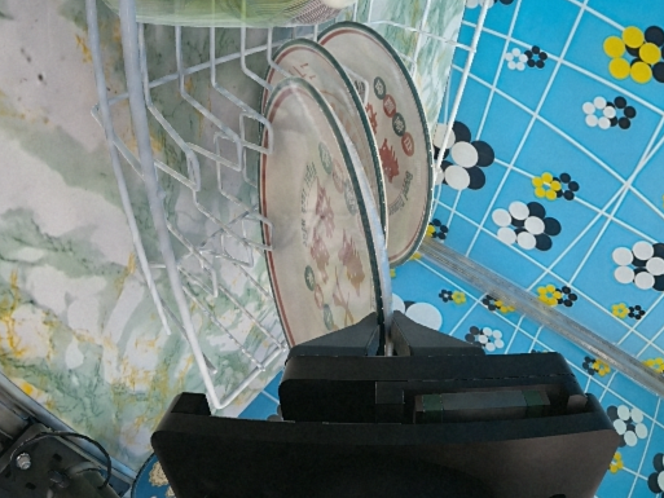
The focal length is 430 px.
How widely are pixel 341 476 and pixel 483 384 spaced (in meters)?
0.04

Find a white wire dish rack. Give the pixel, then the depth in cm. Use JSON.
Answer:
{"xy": [128, 7], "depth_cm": 10.7}

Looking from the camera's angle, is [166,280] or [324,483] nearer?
[324,483]

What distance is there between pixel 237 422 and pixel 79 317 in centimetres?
27.5

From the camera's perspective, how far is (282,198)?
0.29 meters

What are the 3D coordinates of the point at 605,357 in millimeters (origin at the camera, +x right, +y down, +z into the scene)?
(586, 233, 764)

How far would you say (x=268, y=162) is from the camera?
286 millimetres

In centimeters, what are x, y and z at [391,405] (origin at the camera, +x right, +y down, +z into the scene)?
(1.2, 3.2, 8.2)

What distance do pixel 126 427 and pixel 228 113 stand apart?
33.7 cm

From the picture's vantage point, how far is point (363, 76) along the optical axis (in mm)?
309

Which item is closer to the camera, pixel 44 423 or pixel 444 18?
pixel 44 423

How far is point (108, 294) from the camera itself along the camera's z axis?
0.31 m

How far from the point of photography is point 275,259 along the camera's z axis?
0.32 metres

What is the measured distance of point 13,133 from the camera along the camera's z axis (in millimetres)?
187

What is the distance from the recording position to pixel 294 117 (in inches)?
9.05

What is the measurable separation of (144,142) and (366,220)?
0.09 metres

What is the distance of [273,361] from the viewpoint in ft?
2.14

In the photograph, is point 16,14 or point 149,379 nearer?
point 16,14
